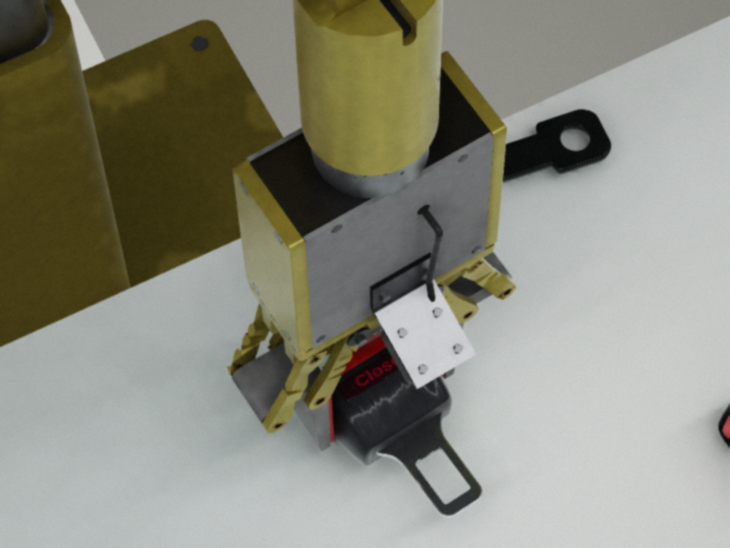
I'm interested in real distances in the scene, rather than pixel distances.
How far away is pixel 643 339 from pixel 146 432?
23.0 centimetres

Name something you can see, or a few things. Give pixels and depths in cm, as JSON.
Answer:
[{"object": "black seat belt buckle", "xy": [540, 158], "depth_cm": 107.0}]

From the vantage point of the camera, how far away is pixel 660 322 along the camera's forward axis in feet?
3.407

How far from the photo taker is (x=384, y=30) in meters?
0.700

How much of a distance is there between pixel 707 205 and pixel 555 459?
0.492 feet

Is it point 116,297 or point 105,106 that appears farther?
point 105,106

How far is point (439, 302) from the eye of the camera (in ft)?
2.854

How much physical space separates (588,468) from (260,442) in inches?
5.77

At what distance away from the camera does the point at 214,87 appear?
5.383ft

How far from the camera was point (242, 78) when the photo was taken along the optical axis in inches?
64.72

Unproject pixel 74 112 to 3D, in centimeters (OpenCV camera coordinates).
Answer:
(-13.9, -7.7, 108.3)

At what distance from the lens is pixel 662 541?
3.247ft

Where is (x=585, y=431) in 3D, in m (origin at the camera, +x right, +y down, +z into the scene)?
(0.099, 0.070, 1.014)

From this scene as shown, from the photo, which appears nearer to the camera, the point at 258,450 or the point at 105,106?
the point at 258,450

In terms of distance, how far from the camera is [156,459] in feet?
3.312

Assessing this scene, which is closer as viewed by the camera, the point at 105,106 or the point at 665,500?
the point at 665,500

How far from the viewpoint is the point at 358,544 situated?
990 millimetres

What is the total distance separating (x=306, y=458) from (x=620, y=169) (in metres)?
0.209
